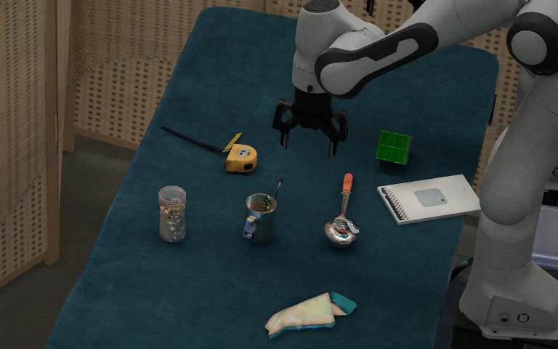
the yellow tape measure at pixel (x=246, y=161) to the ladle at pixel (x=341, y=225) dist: 0.9 feet
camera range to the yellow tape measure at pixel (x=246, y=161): 15.0 feet
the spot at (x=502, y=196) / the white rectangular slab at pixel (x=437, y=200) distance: 1.9 feet
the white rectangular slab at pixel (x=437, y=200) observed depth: 14.9 feet
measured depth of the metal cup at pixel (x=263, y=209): 14.6 feet
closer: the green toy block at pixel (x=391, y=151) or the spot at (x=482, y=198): the spot at (x=482, y=198)
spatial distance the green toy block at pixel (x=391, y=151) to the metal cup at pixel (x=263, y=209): 1.1 feet
